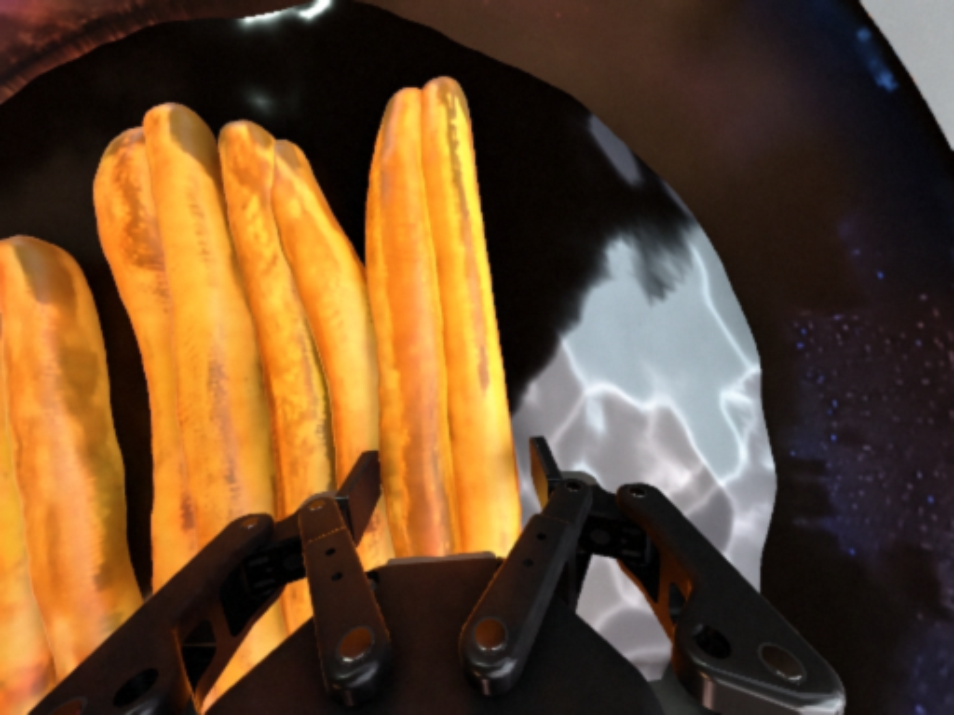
**Question:** Along the gripper's forward direction, how far do the fingertips have left to the spot at (149, 80)?
**Answer:** about 62mm

**Question:** how far do the fingers have to go forward to get to the spot at (716, 140)
**Answer:** about 23mm

**Question:** Find how much the spot at (149, 80) is above or below the end effector axis, per the wrist camera.
**Answer:** up: 194mm

**Question:** Compute the distance from the fingertips to the spot at (15, 107).
**Answer:** about 306mm

**Question:** Is the gripper to the left of the spot at (149, 80) in the image?
**Answer:** no

**Question:** Could you tell me how far to the left or right the spot at (716, 140) is from the fingers?
**Answer:** right: 126mm

